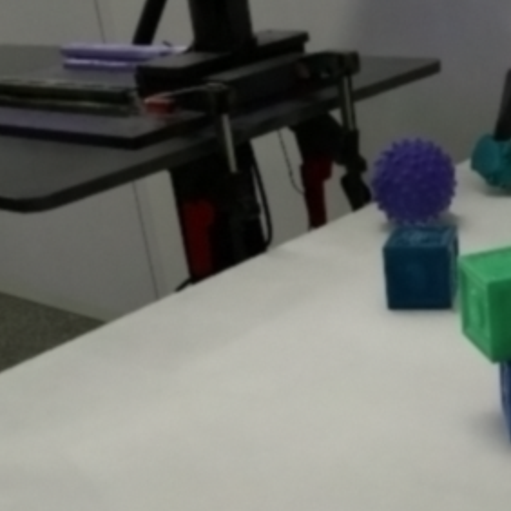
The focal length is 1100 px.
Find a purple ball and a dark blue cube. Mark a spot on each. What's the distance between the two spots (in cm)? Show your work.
Purple ball: pixel (419, 182), depth ≈ 104.1 cm
Dark blue cube: pixel (415, 261), depth ≈ 88.3 cm
Difference in the image plane ≈ 9.8 cm
Depth difference = 104.1 - 88.3 = 15.8 cm
Total distance = √(difference in the image plane² + depth difference²) = √(9.8² + 15.8²) = 18.6 cm
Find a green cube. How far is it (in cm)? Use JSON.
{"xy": [504, 287], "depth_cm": 65.2}
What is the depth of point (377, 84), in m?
1.22
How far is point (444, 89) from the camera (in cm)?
178.0
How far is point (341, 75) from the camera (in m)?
1.14
